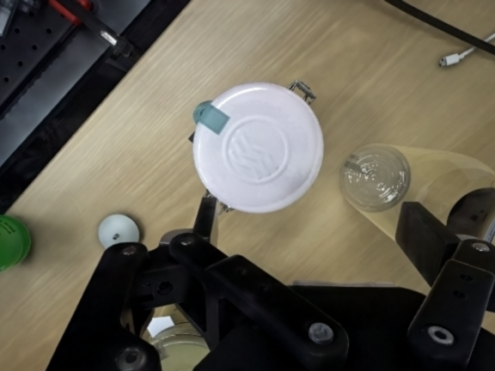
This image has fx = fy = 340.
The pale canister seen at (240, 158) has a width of 9.2 cm.
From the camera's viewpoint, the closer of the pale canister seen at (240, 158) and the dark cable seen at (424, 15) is the pale canister.
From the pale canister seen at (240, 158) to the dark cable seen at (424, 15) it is 28.8 cm.
